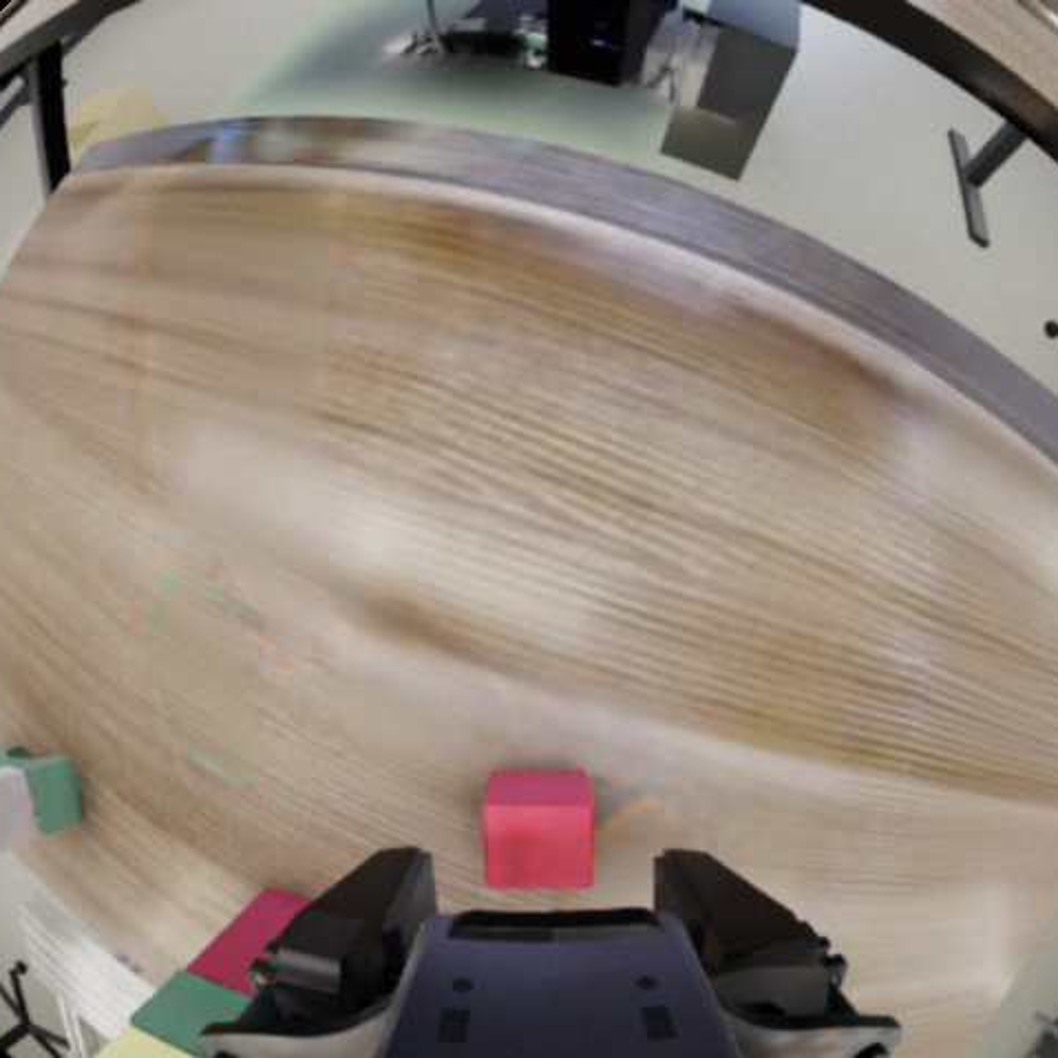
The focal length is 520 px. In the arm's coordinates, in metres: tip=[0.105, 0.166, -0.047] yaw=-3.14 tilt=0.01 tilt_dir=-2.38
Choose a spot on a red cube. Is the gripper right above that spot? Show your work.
Red cube: at (555, 838)
Going straight down, the gripper lands at: (543, 847)
Gap right in the image ≈ 0.004 m
Gap up in the image ≈ 0.003 m
Image right, in the arm's axes = (cos(yaw), sin(yaw)) = (cos(-3.14), sin(-3.14)) = (-1.000, -0.002)
Image up, in the arm's axes = (-sin(yaw), cos(yaw)) = (0.002, -1.000)
Move = gap right × image right + gap up × image up = 0.004 × (-1.000, -0.002) + 0.003 × (0.002, -1.000) = (-0.004, -0.003) m
Goal = tip + move = (0.105, 0.166) + (-0.004, -0.003) = (0.101, 0.163) m
Distance to move = √((-0.004)² + (-0.003)²) = 0.005 m
Lined up (within 0.02 m)? 0.005 < 0.02, so yes
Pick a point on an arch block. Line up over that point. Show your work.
Arch block: at (14, 783)
Going straight down, the gripper lands at: (543, 847)
Gap right in the image ≈ -0.215 m
Gap up in the image ≈ -0.019 m (measured in the arm's xy plane; from this camera angle, the point appears above the landing spot)
Image right, in the arm's axes = (cos(yaw), sin(yaw)) = (cos(-3.14), sin(-3.14)) = (-1.000, -0.002)
Image up, in the arm's axes = (-sin(yaw), cos(yaw)) = (0.002, -1.000)
Move = gap right × image right + gap up × image up = -0.215 × (-1.000, -0.002) + (-0.019) × (0.002, -1.000) = (0.215, 0.019) m
Goal = tip + move = (0.105, 0.166) + (0.215, 0.019) = (0.320, 0.185) m
Distance to move = √(0.215² + 0.019²) = 0.216 m
Lined up to begin with (within 0.02 m)? 0.216 ≥ 0.02, so no
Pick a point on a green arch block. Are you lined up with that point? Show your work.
Green arch block: at (62, 798)
Going straight down, the gripper lands at: (543, 847)
Gap right in the image ≈ -0.212 m
Gap up in the image ≈ -0.031 m (measured in the arm's xy plane; from this camera angle, the point appears above the landing spot)
Image right, in the arm's axes = (cos(yaw), sin(yaw)) = (cos(-3.14), sin(-3.14)) = (-1.000, -0.002)
Image up, in the arm's axes = (-sin(yaw), cos(yaw)) = (0.002, -1.000)
Move = gap right × image right + gap up × image up = -0.212 × (-1.000, -0.002) + (-0.031) × (0.002, -1.000) = (0.212, 0.031) m
Goal = tip + move = (0.105, 0.166) + (0.212, 0.031) = (0.317, 0.197) m
Distance to move = √(0.212² + 0.031²) = 0.214 m
Lined up (within 0.02 m)? 0.214 ≥ 0.02, so no
